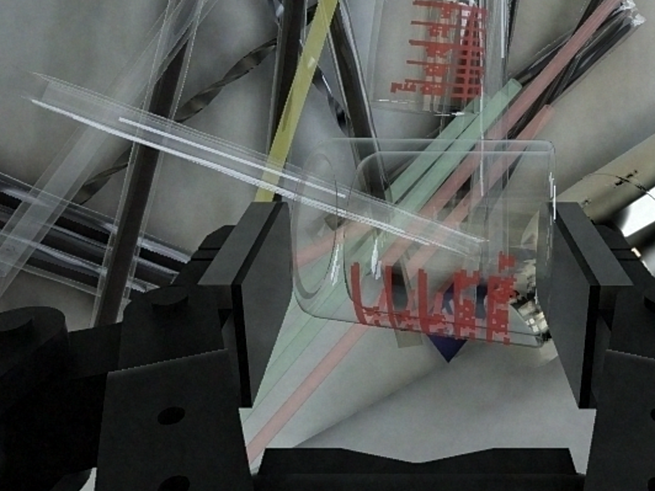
<question>Does the clear measuring glass at column 493, row 223 measure less than 30 mm from side to side?</question>
<answer>no</answer>
<question>Measure the clear measuring glass at column 493, row 223 to the clear straws at column 115, row 116, straight line. (in mm) Number only.</question>
<answer>118</answer>
<question>Could you check which is nearer to the camera, the clear measuring glass at column 493, row 223 or the clear straws at column 115, row 116?</question>
<answer>clear measuring glass</answer>
